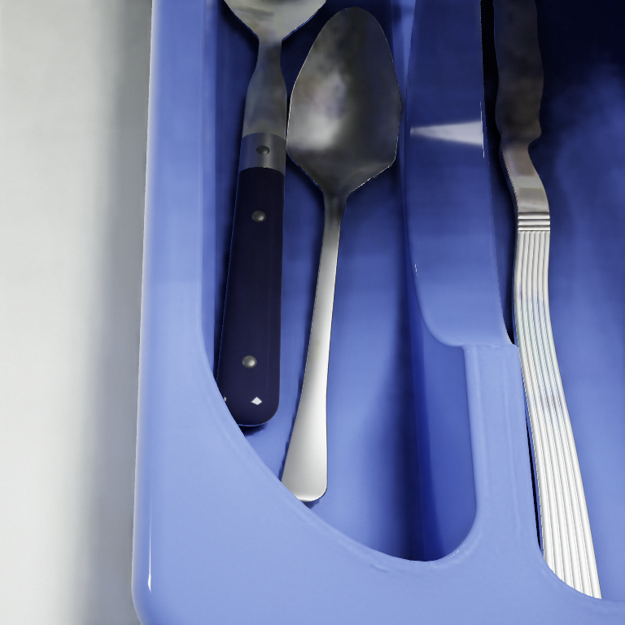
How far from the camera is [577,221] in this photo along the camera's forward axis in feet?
1.377

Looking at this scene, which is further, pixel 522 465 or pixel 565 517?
pixel 565 517

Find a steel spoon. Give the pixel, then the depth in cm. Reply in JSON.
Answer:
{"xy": [344, 155], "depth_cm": 42.5}

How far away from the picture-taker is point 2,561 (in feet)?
1.212

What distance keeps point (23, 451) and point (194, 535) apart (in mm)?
75

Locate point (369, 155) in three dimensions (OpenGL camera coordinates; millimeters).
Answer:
(15, 40, -424)

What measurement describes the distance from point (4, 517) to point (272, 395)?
6.7 cm

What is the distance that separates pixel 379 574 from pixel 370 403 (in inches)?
2.96

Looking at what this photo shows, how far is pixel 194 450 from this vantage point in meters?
0.333

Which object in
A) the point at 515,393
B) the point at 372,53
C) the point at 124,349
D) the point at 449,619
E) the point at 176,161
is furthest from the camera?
the point at 372,53

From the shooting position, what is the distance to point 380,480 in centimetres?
38.1

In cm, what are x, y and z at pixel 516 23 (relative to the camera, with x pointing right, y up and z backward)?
(5.5, 7.8, -44.6)

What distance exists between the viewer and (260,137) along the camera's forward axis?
0.415 m

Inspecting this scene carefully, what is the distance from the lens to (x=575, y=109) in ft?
1.436

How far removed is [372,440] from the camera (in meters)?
0.386

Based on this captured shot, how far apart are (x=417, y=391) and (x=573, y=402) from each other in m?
0.038

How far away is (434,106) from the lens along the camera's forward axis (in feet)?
1.382

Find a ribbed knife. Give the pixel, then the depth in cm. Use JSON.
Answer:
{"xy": [519, 96], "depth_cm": 43.4}

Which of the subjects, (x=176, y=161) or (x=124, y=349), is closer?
(x=176, y=161)
